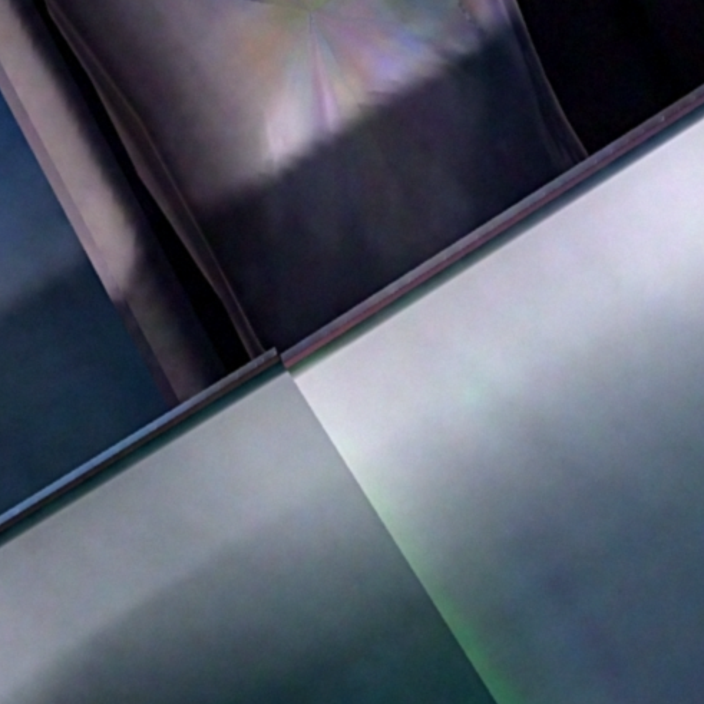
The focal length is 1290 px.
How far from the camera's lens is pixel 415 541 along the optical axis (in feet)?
0.67

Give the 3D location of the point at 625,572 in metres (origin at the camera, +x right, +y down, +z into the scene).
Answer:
(0.043, 0.035, 0.206)

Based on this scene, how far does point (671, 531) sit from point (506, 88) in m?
0.47

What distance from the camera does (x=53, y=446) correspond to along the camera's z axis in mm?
941

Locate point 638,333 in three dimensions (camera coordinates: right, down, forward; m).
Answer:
(0.044, -0.003, 0.204)

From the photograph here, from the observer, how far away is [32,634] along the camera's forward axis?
0.654ft

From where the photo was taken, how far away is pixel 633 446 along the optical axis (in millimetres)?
205

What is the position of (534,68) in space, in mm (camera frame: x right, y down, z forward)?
(91, -142, 665)

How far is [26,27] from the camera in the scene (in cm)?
71.7

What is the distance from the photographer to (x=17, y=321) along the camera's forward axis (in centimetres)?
93.5

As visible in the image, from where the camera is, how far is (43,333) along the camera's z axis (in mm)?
937

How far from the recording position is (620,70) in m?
0.95

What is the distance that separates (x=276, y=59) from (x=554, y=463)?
0.47m

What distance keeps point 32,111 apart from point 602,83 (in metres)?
0.55

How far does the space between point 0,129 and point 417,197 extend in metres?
0.41

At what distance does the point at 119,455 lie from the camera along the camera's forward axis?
0.20 m

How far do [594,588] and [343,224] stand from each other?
45.3 cm
